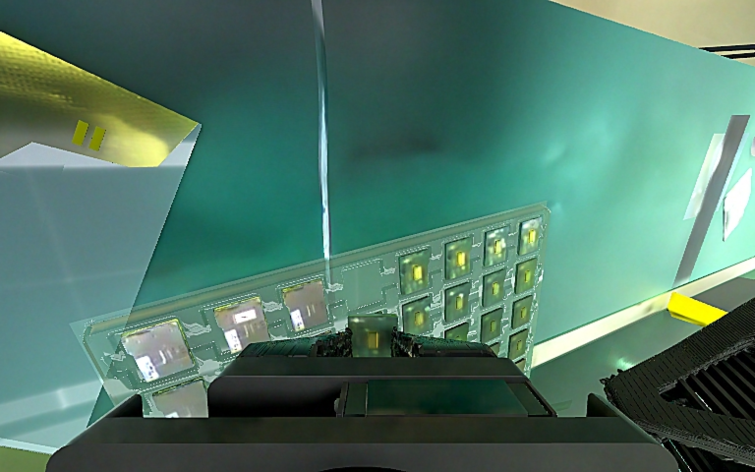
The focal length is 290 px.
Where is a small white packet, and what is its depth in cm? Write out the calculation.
Pixel: (739, 191)
Opposite edges: (722, 236), (744, 174)
Span in the image = sqrt((744 - 722)^2 + (236 - 174)^2) = 66 px
True span ≈ 10.2 cm
Distance from the camera = focal length * true span / span in the image = 290 * 10.2 / 66 = 44.8 cm
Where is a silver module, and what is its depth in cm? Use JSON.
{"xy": [161, 355], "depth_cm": 15.1}
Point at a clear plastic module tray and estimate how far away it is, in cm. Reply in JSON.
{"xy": [355, 287], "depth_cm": 19.6}
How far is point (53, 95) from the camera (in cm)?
11.4
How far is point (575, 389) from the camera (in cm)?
41.5
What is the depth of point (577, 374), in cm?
40.3
